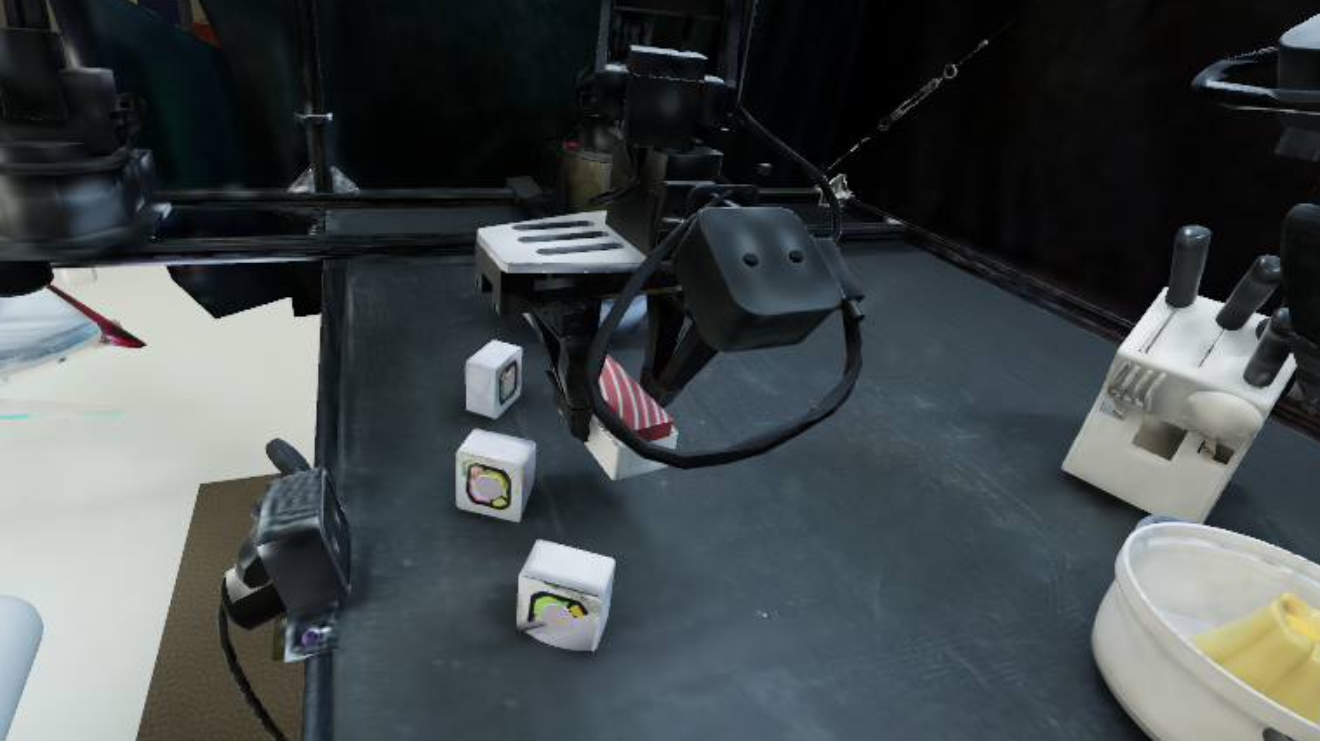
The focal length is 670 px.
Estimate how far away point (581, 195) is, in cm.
73.5
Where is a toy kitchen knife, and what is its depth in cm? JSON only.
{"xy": [1244, 298], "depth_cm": 36.0}
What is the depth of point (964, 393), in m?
0.543
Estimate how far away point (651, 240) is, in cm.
28.1
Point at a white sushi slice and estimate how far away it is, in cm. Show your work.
Location: (555, 604)
Edges: (550, 645), (576, 548)
Span in the image = √((576 - 550)² + (645 - 548)²) = 100 px
Physical span ≈ 4.5 cm
Depth = focal length × physical span / span in the image = 670 × 4.5 / 100 = 30.1 cm
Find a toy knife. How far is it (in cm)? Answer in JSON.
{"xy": [1275, 347], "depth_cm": 33.1}
